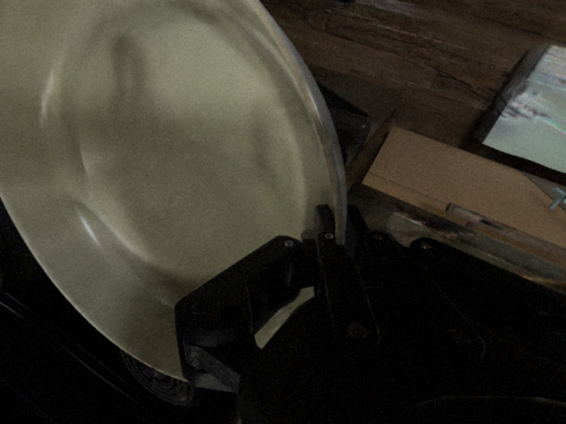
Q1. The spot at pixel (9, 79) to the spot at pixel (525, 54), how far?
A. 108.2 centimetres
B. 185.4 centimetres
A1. A.

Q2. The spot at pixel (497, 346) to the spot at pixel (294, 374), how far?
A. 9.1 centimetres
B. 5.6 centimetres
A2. B.

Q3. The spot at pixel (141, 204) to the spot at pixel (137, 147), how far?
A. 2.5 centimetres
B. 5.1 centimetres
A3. B.

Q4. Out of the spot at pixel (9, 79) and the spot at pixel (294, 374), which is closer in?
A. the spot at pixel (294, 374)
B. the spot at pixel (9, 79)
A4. A.

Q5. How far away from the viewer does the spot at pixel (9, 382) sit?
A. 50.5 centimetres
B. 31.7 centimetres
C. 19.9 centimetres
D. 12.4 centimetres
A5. A.

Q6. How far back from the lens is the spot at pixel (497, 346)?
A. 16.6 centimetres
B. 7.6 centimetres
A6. B.

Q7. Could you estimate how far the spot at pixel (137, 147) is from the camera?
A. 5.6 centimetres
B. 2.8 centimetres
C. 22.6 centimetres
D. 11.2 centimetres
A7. C.

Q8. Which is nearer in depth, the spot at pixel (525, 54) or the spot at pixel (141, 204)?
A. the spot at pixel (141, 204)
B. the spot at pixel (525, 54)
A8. A.

